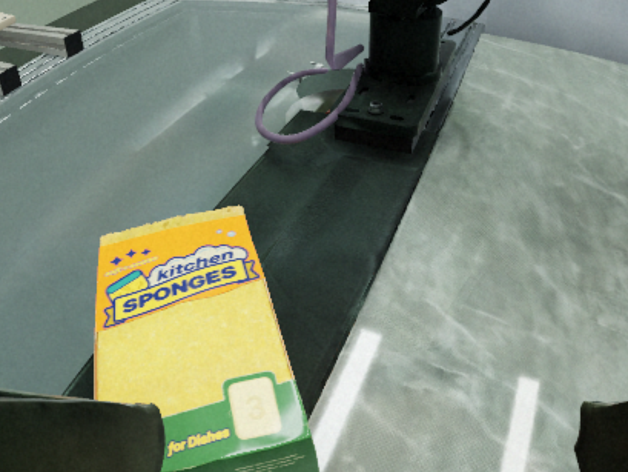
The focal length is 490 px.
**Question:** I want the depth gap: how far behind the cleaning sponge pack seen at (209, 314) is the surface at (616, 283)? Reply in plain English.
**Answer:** About 80 mm.

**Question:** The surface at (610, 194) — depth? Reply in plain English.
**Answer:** It's about 321 mm away.

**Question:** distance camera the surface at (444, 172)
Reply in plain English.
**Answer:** It's about 349 mm away.

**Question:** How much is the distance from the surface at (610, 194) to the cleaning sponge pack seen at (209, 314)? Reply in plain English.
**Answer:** They're about 305 mm apart.

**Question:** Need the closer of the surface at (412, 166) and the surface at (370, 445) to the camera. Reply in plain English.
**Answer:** Looks like the surface at (370, 445).

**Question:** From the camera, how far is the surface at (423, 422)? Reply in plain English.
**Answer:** 210 mm from the camera.

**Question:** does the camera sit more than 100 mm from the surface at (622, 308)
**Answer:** Yes

